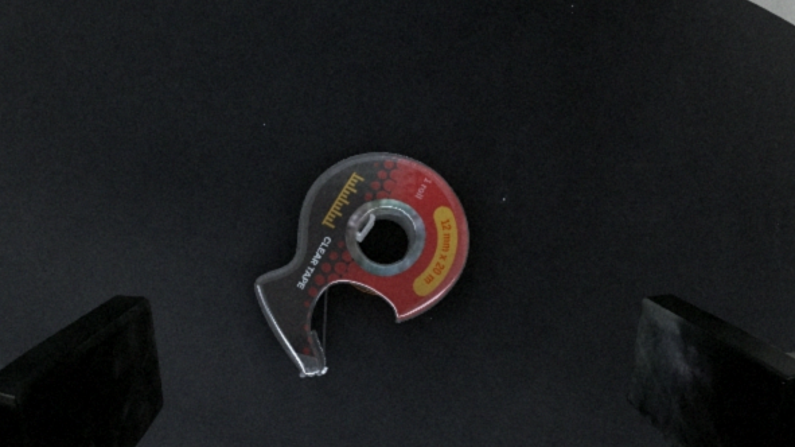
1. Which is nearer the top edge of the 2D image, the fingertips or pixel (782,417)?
The fingertips.
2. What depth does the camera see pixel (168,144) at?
Around 21.0 centimetres.
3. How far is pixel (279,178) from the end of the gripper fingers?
Around 12.9 centimetres.
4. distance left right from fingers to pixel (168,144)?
10.0 centimetres to the left.
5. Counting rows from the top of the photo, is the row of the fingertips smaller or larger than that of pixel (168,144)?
Larger.
